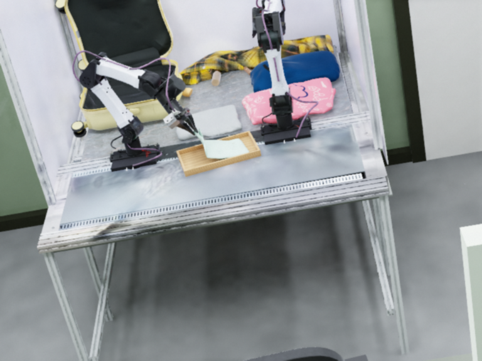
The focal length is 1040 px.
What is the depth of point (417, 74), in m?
4.970
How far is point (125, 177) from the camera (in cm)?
402.5
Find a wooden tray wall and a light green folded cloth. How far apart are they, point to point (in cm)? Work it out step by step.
Wooden tray wall: pixel (249, 154), depth ≈ 395.1 cm
Light green folded cloth: pixel (216, 146), depth ≈ 401.0 cm
Difference in the image plane ≈ 13.1 cm
Depth difference = 401.0 − 395.1 = 5.9 cm
Distance = √(difference in the image plane² + depth difference²) = √(13.1² + 5.9²) = 14.4 cm
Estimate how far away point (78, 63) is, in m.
4.731
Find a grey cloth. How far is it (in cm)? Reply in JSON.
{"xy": [208, 125], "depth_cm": 424.5}
